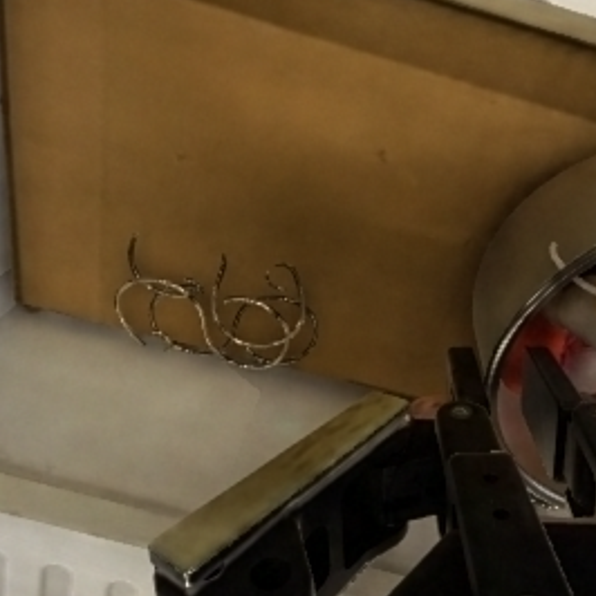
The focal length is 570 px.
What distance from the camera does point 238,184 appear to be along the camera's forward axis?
19.9 cm

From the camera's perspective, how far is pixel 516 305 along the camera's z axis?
0.153 metres

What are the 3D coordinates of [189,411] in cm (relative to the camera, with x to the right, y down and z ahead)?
(-3.7, 4.1, 21.3)

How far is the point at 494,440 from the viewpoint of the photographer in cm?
11.0

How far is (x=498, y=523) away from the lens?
0.083m

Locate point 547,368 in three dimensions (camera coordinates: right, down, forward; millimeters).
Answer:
(67, 19, 143)

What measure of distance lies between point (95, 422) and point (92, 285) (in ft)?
0.189

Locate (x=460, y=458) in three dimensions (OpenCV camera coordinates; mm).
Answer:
(30, 28, 99)

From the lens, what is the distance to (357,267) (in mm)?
209

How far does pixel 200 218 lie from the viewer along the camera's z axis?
0.685 ft

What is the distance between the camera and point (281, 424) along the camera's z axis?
217 millimetres

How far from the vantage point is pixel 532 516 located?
83 mm

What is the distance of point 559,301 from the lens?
155 mm
